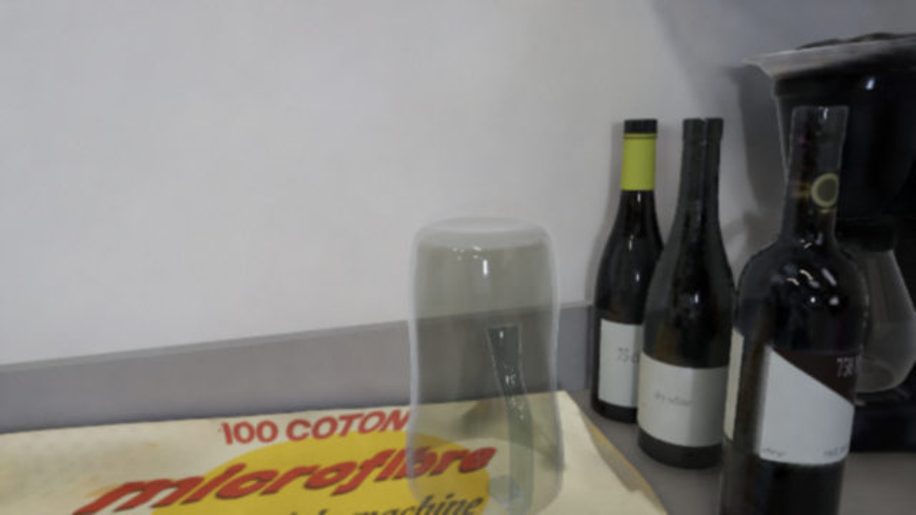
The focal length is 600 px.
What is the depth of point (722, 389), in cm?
50.4
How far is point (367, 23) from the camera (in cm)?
55.0
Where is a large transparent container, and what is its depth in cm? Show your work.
Location: (465, 366)
Edges: (412, 365), (554, 365)
Size in the image = 554 − 412 = 142 px
Physical size ≈ 10.8 cm
Distance from the camera = focal length × physical size ÷ size in the image = 600 × 10.8 ÷ 142 = 45.6 cm
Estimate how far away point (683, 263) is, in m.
0.49
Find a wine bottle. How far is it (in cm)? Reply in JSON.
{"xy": [812, 346], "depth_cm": 35.6}
